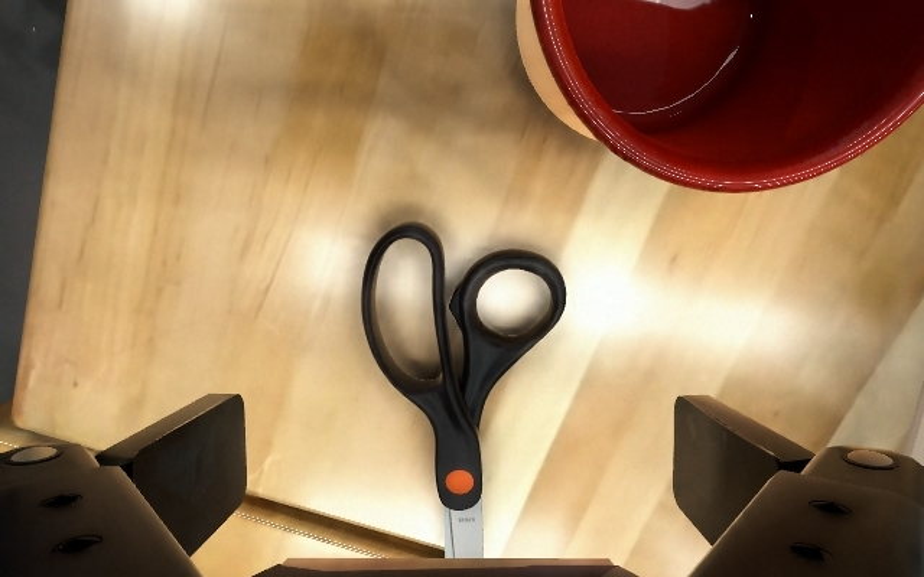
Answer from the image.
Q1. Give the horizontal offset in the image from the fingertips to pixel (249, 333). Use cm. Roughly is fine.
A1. left by 8 cm

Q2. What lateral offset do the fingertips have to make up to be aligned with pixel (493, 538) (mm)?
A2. right by 14 mm

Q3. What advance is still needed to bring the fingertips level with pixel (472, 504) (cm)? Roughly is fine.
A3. 9 cm

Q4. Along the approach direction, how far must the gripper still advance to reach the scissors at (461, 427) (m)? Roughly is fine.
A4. 0.08 m

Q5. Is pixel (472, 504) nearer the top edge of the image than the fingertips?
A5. no

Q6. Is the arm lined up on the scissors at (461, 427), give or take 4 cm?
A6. yes

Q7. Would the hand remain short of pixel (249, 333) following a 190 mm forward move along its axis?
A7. no

